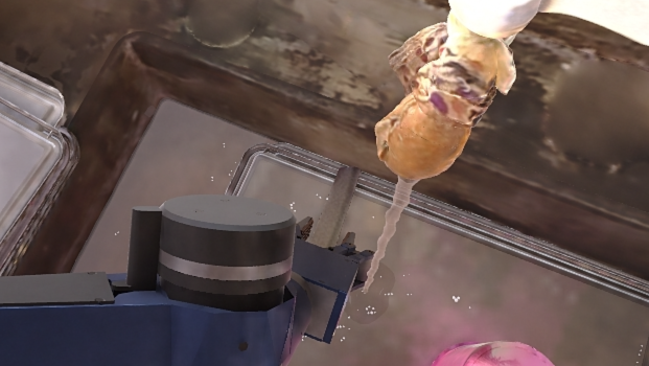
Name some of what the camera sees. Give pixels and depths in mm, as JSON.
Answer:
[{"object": "metal tray", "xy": [478, 230], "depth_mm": 675}, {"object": "lumpy brown tap spout", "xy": [440, 100], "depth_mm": 228}, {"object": "flat grey-brown strip", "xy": [344, 180], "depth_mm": 683}]

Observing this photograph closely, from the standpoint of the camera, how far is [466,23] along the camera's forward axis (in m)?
0.213

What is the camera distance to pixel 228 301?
25.9 cm

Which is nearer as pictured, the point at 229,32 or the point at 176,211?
the point at 176,211

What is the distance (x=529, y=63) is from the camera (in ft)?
1.983

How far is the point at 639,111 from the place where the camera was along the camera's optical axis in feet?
1.932

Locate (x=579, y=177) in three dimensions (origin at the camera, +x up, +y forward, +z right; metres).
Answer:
(0.006, 0.570, 0.221)

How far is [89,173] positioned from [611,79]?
1.687ft

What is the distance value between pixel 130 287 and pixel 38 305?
0.039 metres

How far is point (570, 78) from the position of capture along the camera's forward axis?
0.599m

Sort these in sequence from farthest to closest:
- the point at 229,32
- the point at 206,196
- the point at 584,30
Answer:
the point at 229,32 → the point at 584,30 → the point at 206,196

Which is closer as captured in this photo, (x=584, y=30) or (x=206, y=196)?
(x=206, y=196)

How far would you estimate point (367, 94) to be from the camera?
0.596 meters

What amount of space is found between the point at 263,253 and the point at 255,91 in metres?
0.374

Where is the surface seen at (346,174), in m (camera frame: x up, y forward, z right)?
(0.010, 0.686, 0.023)

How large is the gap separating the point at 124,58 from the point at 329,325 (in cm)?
35.4

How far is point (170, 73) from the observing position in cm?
65.5

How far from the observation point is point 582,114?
58.8 cm
